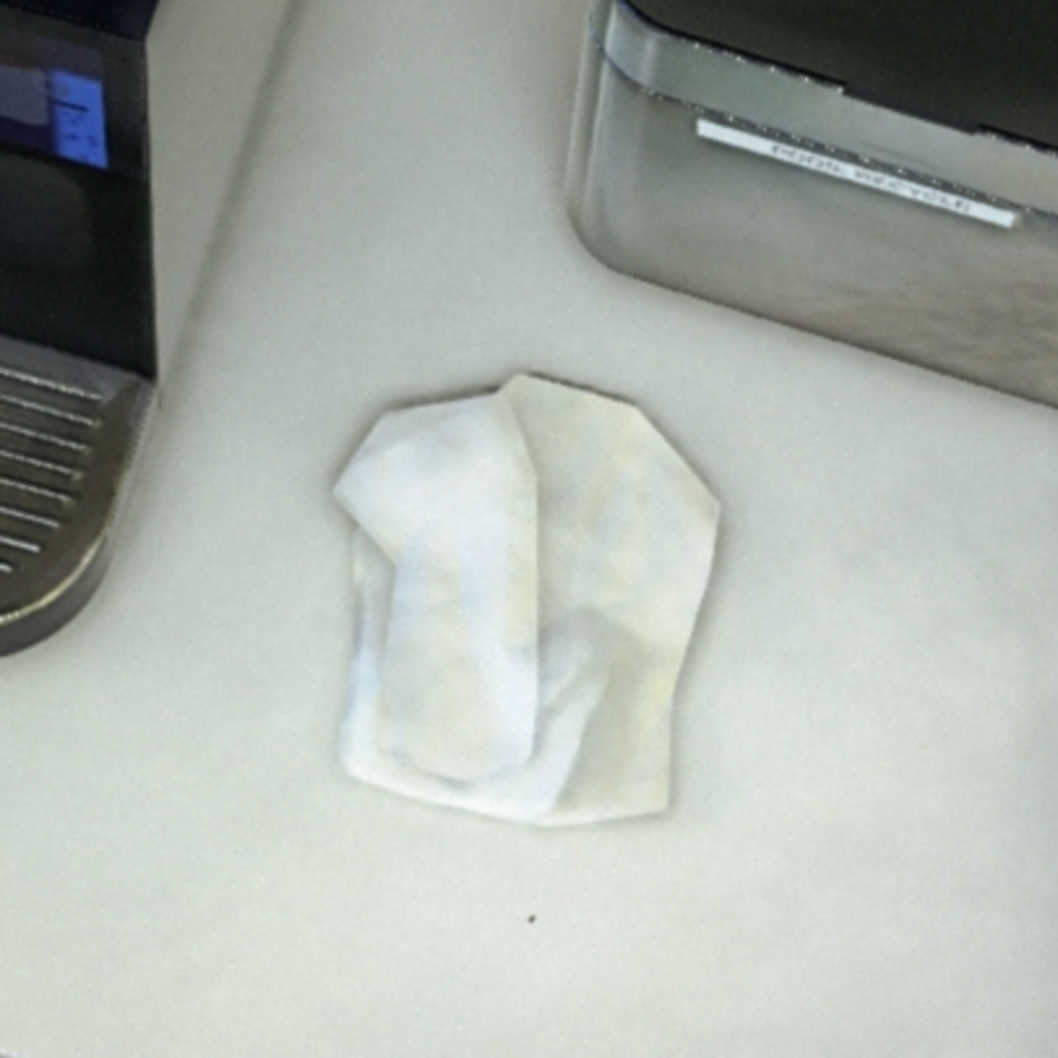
Can you tell whether the white crumpled napkin is broader than 0.055 m?
1: Yes 2: No
1
How far into the scene is the container at pixel x=991, y=71, counting from the camera?
1: 3.57 m 2: 1.72 m
2
Give the depth of the white crumpled napkin relative to the camera.
1: 1.00 m 2: 0.55 m 3: 1.84 m 4: 3.38 m
3
